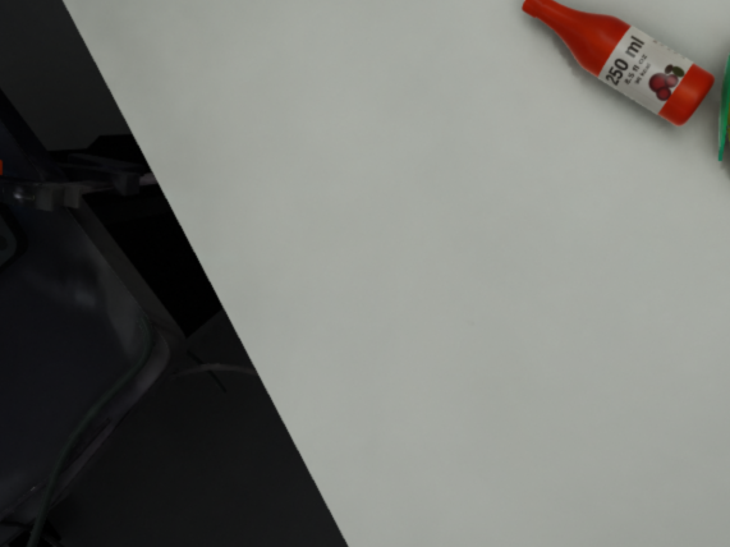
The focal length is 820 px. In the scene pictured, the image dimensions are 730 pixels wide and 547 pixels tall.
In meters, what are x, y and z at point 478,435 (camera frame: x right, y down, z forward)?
(0.073, 0.103, 0.527)

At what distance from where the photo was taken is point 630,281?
0.479m

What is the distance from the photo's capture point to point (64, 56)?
4.838 feet

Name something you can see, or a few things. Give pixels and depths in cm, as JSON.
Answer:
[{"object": "red bottle", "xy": [665, 76], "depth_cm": 42.2}]

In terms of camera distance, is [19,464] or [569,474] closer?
[569,474]

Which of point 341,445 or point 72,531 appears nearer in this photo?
point 341,445

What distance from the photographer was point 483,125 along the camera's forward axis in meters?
0.490

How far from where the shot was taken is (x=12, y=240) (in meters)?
0.598

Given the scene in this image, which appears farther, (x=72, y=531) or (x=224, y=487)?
(x=72, y=531)

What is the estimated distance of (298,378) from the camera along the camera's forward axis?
562 millimetres

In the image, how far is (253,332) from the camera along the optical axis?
567mm

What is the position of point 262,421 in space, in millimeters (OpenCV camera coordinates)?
(-181, 262, 1477)

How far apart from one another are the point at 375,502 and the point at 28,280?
301 millimetres

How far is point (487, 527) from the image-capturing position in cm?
53.7

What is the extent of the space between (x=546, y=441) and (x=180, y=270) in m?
0.827

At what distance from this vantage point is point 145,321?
1.897ft

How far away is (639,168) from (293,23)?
231mm

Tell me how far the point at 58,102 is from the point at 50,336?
100.0 cm
